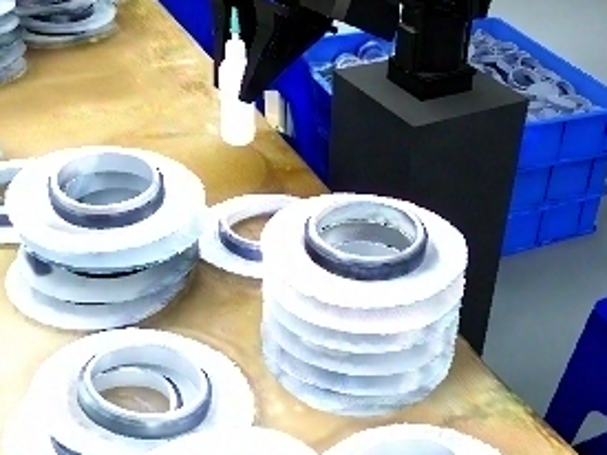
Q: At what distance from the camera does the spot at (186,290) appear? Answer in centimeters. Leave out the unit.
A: 55.1
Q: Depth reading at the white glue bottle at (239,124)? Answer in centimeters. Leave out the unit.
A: 60.5
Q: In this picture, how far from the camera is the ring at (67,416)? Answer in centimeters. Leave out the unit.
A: 42.7
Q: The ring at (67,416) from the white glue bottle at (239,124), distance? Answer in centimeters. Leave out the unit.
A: 25.2
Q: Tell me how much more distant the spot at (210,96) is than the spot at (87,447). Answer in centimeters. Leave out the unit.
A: 38.7
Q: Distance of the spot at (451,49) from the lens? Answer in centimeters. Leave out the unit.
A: 79.6
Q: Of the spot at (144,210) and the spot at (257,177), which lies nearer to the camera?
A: spot at (144,210)
